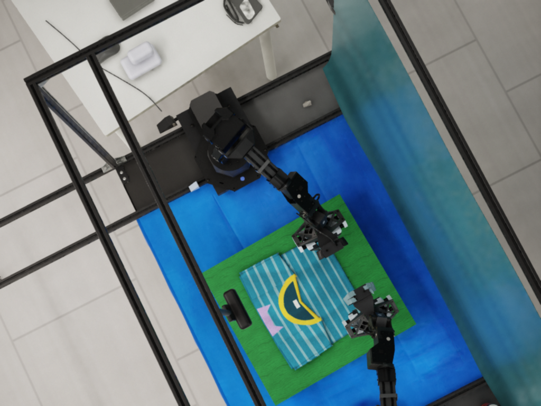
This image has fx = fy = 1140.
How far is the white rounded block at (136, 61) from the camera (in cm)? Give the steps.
Actual span ≈ 11.2 cm
Edge pixels: (124, 69), (156, 50)
Apparent span = √((156 − 124)² + (69 − 50)²) = 37 px
Depth = focal length × actual span ÷ apparent span = 1140 × 11.2 ÷ 37 = 345.1 cm
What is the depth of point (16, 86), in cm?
423.3
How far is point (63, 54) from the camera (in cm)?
349.5
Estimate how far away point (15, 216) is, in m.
3.39
